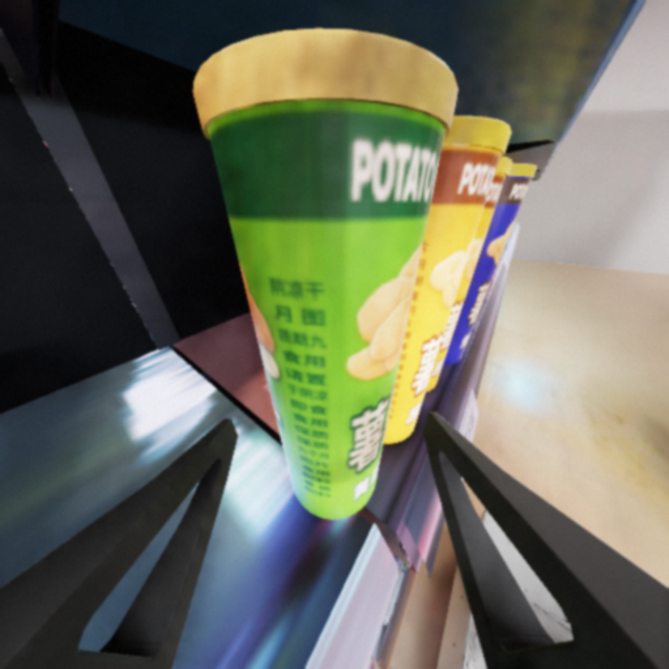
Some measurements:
the spot at x=161, y=212 side relative to gripper (left/right) = Left.
lateral correction for the spot at x=9, y=273 = Left.
jaw tips to the spot at x=208, y=231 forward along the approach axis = 29 cm.
the spot at x=208, y=231 left/right of gripper = Left.
